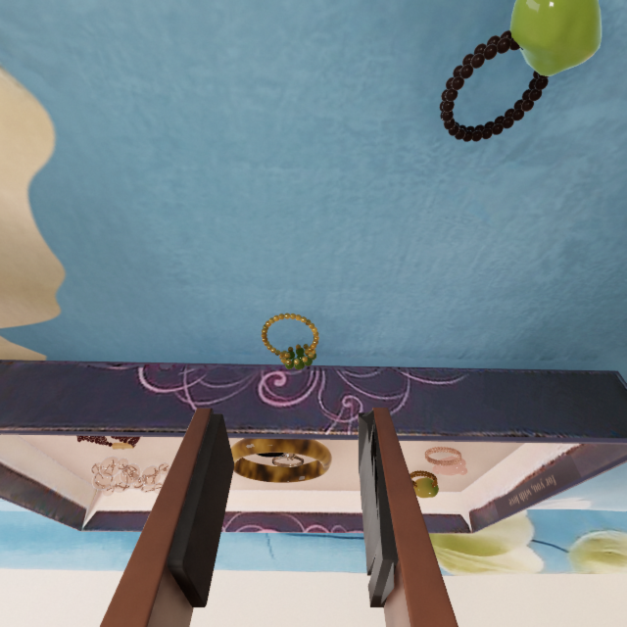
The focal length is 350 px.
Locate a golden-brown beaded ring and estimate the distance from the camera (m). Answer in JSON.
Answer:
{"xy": [424, 488], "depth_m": 0.246}

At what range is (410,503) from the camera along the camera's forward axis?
7.3cm

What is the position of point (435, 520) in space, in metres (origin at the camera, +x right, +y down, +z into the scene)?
(0.097, 0.165, 0.274)

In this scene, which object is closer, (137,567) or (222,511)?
(137,567)

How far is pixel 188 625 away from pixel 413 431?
8.8 cm

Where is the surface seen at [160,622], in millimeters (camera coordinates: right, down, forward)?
(-28, 56, 62)

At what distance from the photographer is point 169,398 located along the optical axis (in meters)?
0.135

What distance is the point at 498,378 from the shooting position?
0.146m

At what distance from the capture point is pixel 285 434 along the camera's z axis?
0.417 feet

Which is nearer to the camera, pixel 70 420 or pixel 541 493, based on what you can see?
pixel 70 420

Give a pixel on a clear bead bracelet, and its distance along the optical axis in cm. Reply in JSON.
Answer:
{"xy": [128, 472], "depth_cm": 21.6}

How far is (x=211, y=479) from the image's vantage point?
83 millimetres

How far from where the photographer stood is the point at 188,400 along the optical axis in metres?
0.135

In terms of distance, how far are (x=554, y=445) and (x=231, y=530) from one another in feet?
0.751

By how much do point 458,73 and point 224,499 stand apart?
0.113m

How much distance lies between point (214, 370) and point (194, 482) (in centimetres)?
6.9

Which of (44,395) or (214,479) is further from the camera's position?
(44,395)

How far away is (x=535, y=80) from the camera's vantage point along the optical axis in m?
0.067

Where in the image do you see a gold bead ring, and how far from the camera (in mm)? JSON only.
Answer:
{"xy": [287, 361], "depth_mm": 129}

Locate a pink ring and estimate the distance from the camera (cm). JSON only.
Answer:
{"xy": [457, 462], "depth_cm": 21.2}

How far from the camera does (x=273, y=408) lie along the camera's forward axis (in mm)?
134
